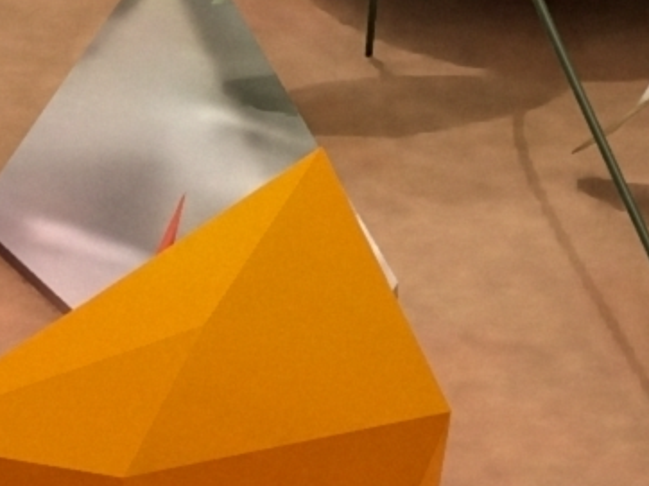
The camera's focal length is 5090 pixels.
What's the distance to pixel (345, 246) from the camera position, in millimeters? 462 millimeters
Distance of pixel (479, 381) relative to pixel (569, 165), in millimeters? 41 millimeters
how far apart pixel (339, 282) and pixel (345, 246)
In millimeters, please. 4 millimeters
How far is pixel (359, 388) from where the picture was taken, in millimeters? 455 millimeters
